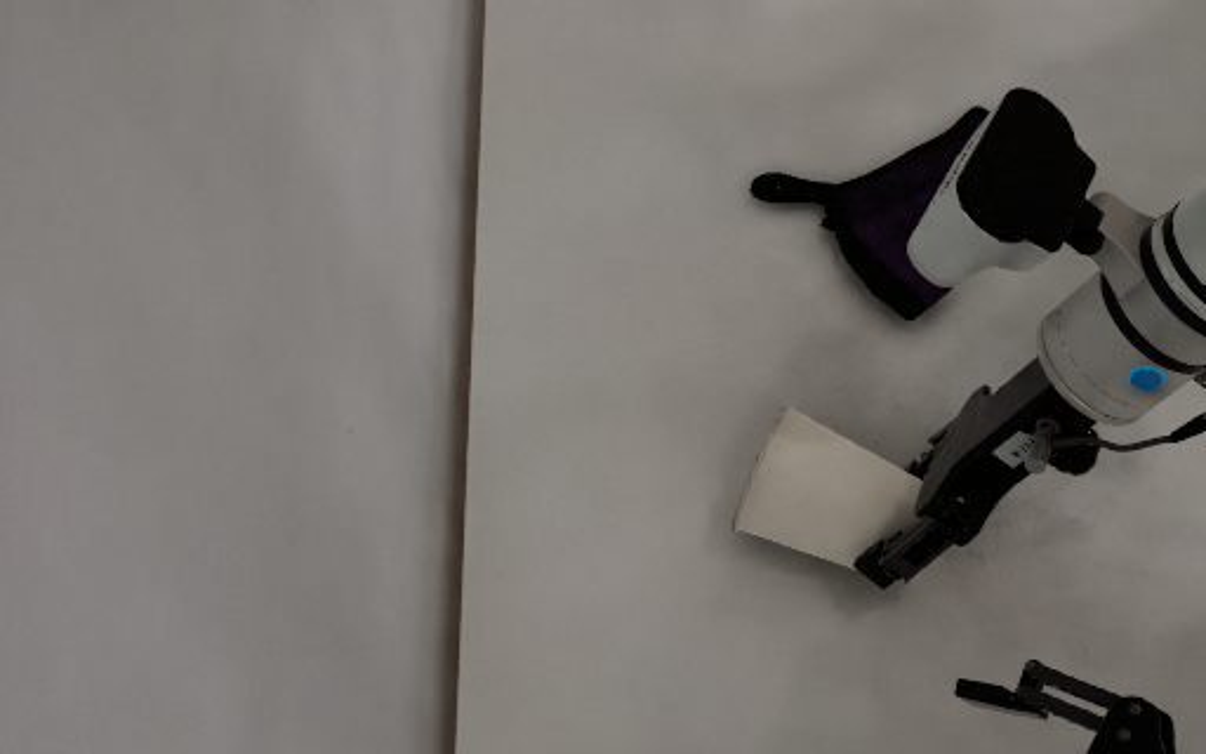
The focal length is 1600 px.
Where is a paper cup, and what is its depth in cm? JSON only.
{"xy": [875, 498], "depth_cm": 75.8}
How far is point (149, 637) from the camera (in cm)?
47.7
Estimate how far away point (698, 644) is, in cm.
79.6
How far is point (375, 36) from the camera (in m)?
0.799
